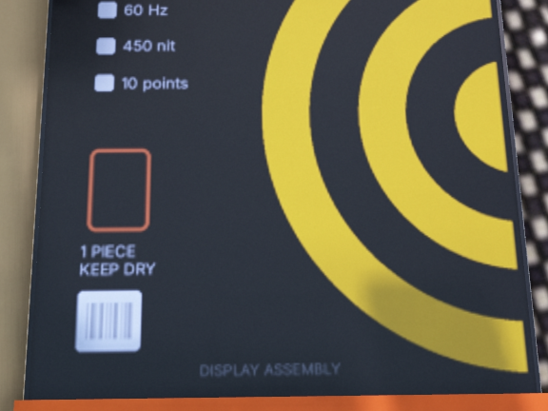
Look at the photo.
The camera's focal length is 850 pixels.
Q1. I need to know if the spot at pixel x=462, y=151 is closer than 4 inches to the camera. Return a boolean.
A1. False

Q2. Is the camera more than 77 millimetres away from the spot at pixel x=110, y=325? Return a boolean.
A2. True

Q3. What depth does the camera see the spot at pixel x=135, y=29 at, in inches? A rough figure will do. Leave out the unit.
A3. 6

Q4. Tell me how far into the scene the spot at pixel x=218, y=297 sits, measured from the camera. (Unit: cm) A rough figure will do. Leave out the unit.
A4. 14

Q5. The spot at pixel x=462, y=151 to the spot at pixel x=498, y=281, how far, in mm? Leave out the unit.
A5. 24

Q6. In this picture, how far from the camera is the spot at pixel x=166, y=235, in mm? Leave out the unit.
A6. 146

